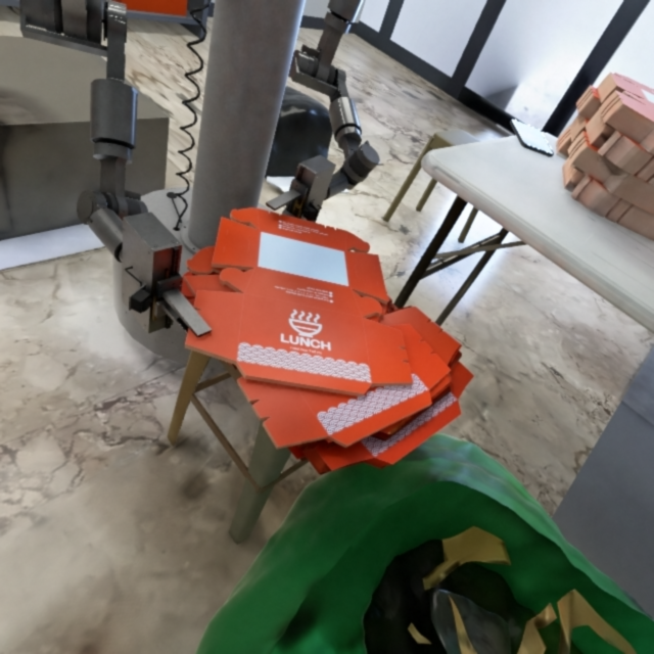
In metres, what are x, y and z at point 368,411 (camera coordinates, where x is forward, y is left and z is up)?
(0.655, -0.059, -0.120)

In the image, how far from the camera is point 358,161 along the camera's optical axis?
1072 mm

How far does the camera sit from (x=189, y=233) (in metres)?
1.16

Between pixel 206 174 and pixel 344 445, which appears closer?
pixel 344 445

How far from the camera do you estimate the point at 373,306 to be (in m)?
0.81

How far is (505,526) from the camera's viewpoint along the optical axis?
79.4 centimetres

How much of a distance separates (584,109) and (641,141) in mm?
266

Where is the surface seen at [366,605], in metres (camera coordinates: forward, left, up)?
(0.723, -0.062, -0.439)

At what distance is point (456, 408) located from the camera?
747mm

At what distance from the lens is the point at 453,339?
82.6cm

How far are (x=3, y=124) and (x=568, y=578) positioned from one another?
1.59 meters

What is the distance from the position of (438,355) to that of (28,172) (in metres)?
1.23

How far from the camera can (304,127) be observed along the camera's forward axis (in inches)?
82.88

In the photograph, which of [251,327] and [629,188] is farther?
[629,188]

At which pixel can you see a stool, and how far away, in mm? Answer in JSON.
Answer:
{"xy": [249, 503], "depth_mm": 887}

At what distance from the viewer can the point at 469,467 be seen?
889 millimetres

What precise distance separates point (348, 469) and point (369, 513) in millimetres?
157

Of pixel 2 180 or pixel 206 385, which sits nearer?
pixel 206 385
